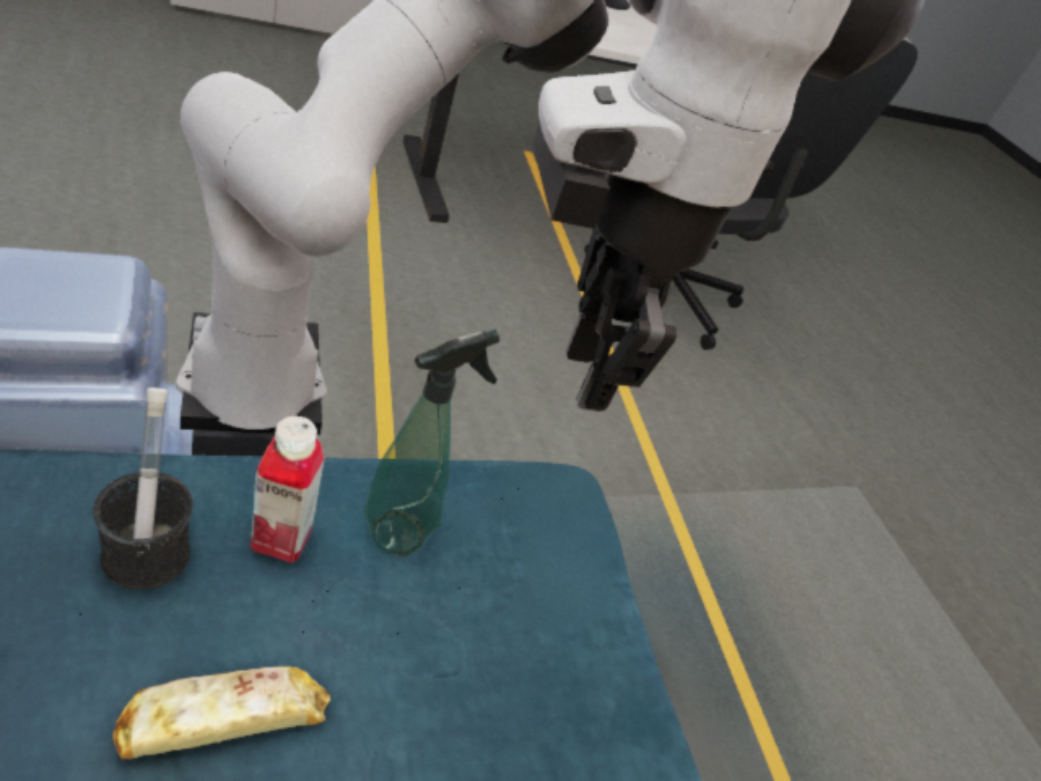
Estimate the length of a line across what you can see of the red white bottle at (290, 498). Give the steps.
Real span: about 6.4 cm
Opposite edges: (255, 493), (315, 503)
Span in pixels = sqrt((315 - 255)^2 + (503 - 493)^2) = 61 px
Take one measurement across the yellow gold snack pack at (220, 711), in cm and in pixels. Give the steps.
Real span: about 5.8 cm
Opposite edges: (214, 675), (225, 740)
Span in pixels = sqrt((225 - 214)^2 + (740 - 675)^2) = 66 px
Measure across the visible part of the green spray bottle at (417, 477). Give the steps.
Real span: about 8.1 cm
Opposite edges: (377, 468), (448, 485)
Span in pixels = sqrt((448 - 377)^2 + (485 - 468)^2) = 73 px
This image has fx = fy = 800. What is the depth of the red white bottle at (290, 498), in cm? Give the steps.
Distance from the camera = focal length * real span / span in pixels = 800 * 6.4 / 61 = 83.9 cm
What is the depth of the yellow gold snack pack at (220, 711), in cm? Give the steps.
Distance from the camera = focal length * real span / span in pixels = 800 * 5.8 / 66 = 70.3 cm
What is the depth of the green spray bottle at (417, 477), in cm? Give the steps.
Distance from the camera = focal length * real span / span in pixels = 800 * 8.1 / 73 = 88.8 cm
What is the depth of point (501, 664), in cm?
88.0
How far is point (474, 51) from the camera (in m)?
0.858
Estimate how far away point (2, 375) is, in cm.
101.3
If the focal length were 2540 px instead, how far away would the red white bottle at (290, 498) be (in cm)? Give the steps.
Distance from the camera = focal length * real span / span in pixels = 2540 * 6.4 / 61 = 266.5 cm
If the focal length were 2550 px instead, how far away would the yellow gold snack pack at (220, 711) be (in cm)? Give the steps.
Distance from the camera = focal length * real span / span in pixels = 2550 * 5.8 / 66 = 224.1 cm
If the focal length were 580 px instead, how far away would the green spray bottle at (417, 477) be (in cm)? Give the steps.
Distance from the camera = focal length * real span / span in pixels = 580 * 8.1 / 73 = 64.4 cm
